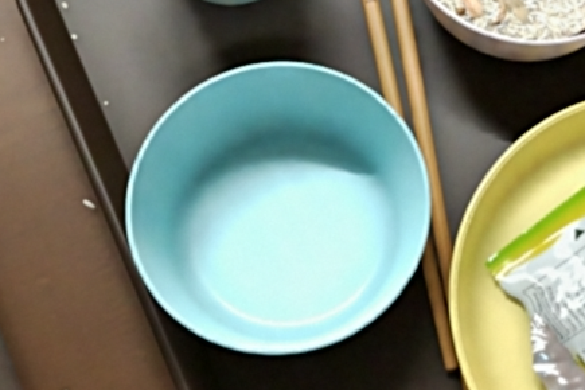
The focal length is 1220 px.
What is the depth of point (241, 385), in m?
0.50
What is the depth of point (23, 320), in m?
0.51
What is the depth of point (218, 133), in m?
0.52
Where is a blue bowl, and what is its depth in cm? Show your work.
Pixel: (249, 184)
Endpoints: (126, 208), (430, 208)
Apparent size = 430 - 126 = 304 px
True size ~ 11.9 cm
Distance = focal length * true size / apparent size = 1220 * 11.9 / 304 = 47.8 cm
